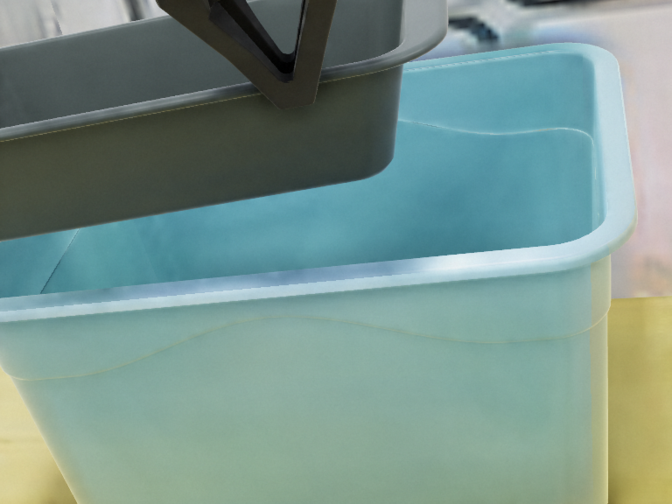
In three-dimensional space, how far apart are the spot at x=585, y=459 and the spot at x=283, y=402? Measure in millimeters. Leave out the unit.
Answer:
141
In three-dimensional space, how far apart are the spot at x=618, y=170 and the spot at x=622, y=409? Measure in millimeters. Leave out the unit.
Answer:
176
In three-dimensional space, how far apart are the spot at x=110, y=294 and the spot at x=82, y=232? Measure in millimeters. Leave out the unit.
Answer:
170
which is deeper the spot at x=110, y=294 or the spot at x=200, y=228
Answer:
spot at x=200, y=228
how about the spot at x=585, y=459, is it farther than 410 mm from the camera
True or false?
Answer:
True
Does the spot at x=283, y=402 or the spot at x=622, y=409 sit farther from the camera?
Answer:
spot at x=622, y=409
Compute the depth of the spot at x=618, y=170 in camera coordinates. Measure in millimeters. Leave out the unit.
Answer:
534
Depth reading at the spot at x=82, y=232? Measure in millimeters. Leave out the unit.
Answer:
693
